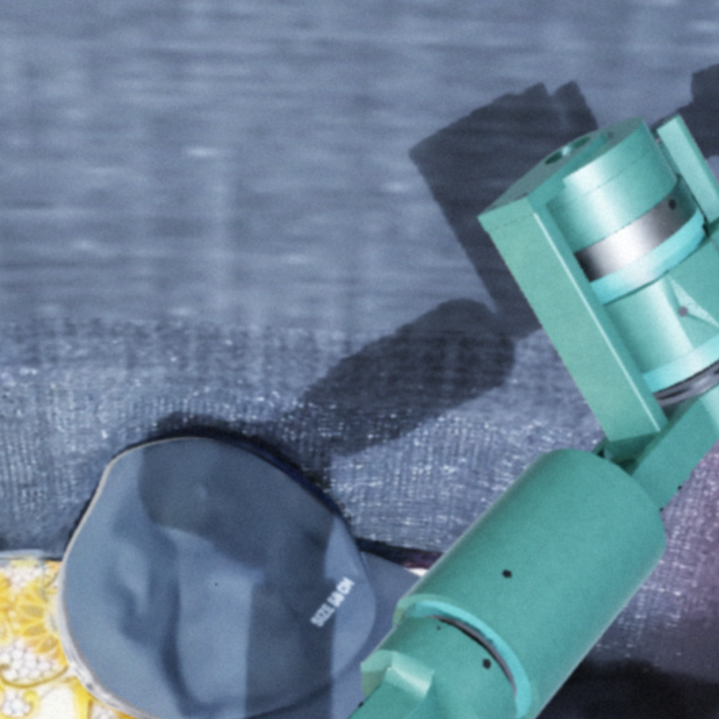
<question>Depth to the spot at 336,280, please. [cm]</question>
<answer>About 91.0 centimetres.</answer>
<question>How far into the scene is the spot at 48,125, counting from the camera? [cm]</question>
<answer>About 84.3 centimetres.</answer>
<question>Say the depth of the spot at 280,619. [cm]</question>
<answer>About 89.7 centimetres.</answer>
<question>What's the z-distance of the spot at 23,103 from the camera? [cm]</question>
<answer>About 83.4 centimetres.</answer>
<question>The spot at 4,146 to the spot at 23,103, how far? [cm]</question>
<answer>About 2.9 centimetres.</answer>
